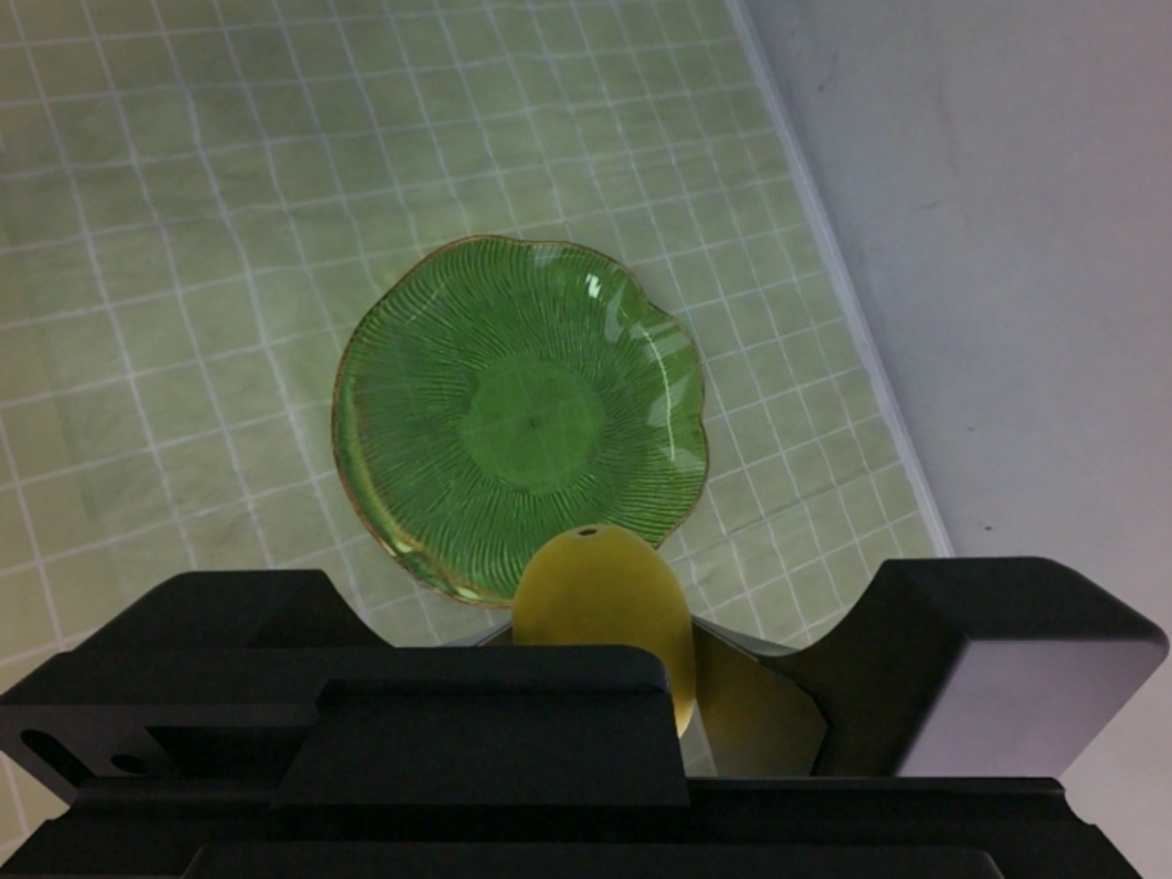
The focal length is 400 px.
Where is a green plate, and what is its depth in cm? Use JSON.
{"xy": [598, 382], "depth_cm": 28.9}
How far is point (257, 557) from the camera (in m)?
0.243
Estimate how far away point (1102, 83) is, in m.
0.196
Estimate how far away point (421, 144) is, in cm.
28.7
